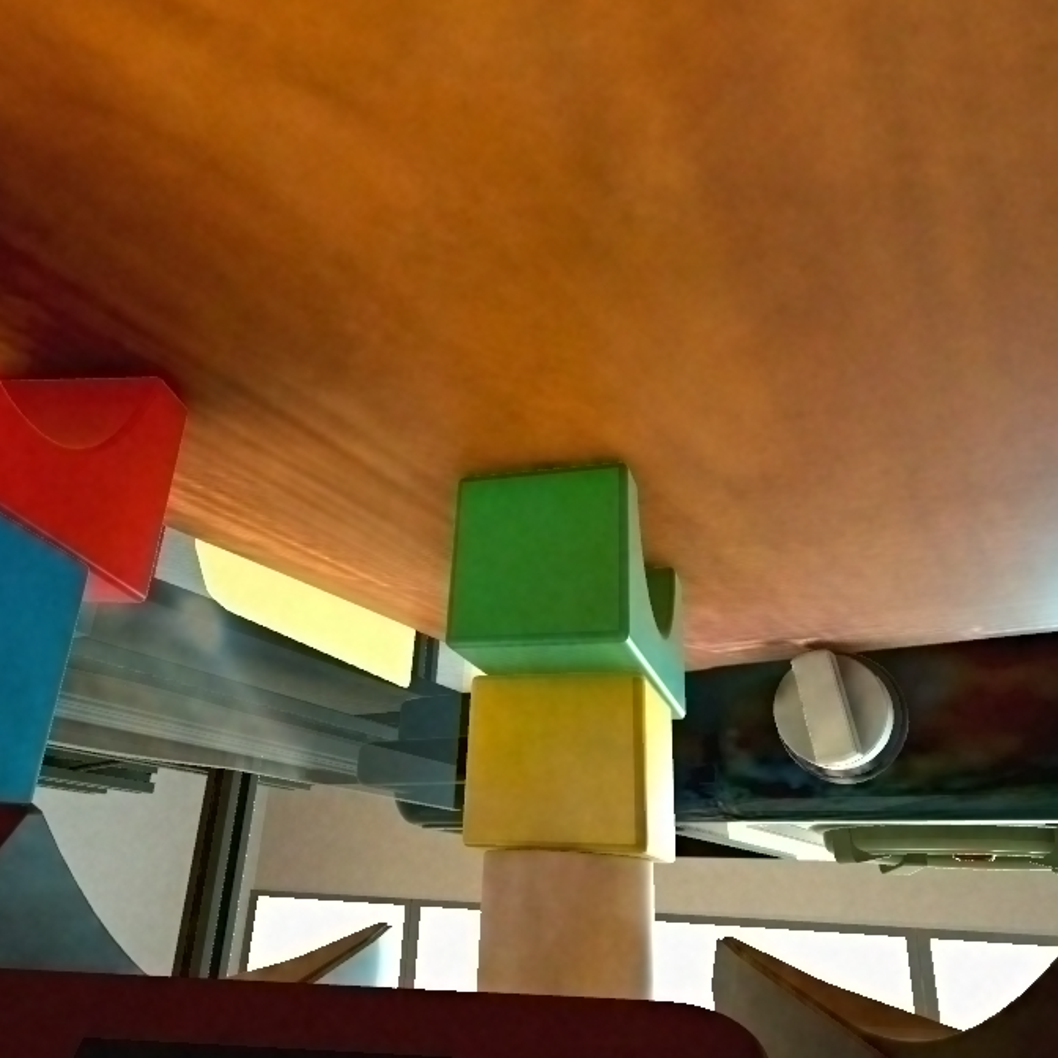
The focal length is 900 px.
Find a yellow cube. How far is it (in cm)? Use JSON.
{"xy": [565, 745], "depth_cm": 14.8}
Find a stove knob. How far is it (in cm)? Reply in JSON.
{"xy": [838, 693], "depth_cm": 22.9}
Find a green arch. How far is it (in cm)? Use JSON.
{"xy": [580, 569], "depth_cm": 14.2}
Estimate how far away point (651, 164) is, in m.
0.090
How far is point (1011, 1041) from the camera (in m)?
0.061
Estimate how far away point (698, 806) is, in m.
0.260
